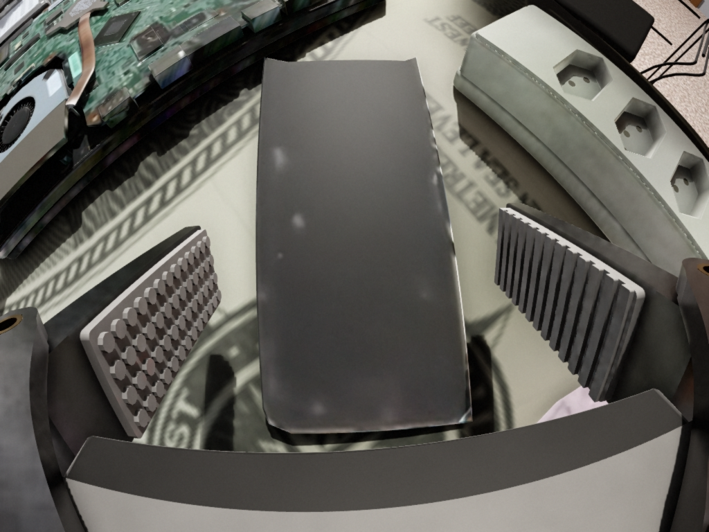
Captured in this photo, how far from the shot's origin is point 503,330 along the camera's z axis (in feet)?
0.386

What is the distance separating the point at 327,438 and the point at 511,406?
0.208 feet

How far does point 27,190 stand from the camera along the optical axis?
12.1 centimetres

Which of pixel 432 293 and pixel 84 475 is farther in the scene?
pixel 432 293

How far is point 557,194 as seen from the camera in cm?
13.0

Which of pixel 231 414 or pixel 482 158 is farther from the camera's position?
pixel 482 158

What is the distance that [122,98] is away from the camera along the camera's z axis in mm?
117

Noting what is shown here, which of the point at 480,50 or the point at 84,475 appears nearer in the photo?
the point at 84,475

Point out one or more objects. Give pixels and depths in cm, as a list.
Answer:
- flat black panel (331, 288): 11.6 cm

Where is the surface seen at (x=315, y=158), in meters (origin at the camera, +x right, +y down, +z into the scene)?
(-0.014, -0.039, 0.127)

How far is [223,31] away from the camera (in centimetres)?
12.4

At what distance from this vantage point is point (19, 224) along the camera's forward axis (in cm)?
11.5

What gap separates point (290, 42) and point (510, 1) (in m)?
0.129

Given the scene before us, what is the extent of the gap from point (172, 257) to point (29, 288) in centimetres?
12.7

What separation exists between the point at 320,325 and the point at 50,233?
0.139 meters

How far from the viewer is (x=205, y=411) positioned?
112mm

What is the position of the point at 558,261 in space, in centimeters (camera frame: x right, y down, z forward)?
(4.0, -0.1, 6.3)

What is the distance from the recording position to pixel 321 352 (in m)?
0.111
